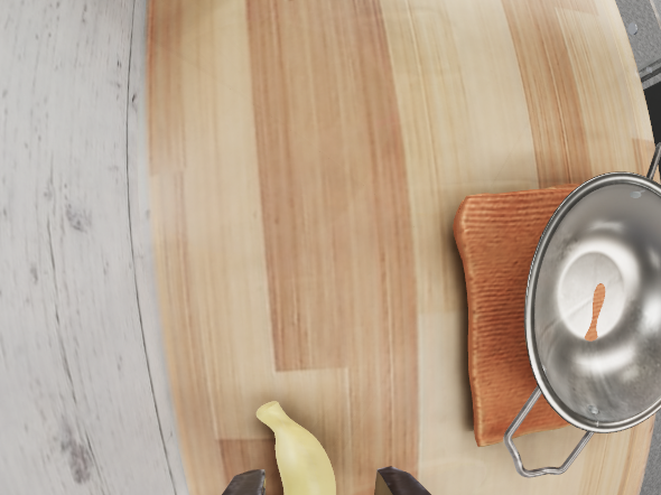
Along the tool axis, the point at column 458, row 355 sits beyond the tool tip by 1.7 cm.
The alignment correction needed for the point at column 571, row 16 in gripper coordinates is 12.7 cm right and 21.8 cm up.
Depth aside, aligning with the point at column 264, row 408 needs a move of 2.3 cm left and 3.1 cm up.
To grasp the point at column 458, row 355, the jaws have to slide right.
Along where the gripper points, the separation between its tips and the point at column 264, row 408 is 1.4 cm.
